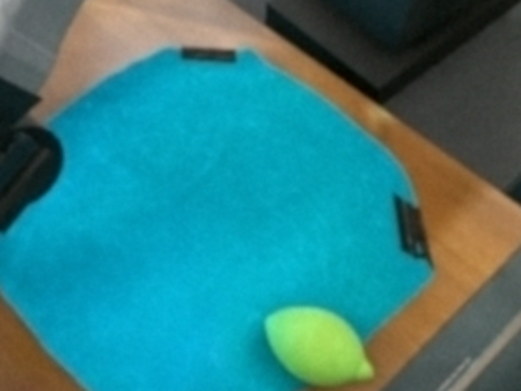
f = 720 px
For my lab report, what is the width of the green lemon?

About 0.057 m

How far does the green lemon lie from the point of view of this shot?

About 0.455 m

